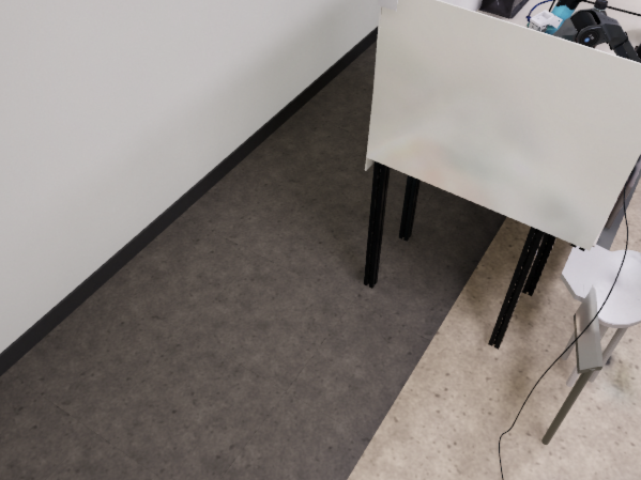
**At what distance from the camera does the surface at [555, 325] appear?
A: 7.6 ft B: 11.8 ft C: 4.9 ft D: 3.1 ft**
A: 7.6 ft

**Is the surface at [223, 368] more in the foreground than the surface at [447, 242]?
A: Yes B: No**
A: Yes

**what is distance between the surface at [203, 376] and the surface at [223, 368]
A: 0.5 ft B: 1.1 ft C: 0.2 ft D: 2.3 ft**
C: 0.2 ft

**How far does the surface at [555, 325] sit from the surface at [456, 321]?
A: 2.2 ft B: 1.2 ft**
B: 1.2 ft

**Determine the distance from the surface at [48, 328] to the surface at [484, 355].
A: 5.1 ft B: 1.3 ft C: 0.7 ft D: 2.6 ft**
A: 5.1 ft

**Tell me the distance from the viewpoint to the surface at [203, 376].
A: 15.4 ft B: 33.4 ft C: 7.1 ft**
C: 7.1 ft

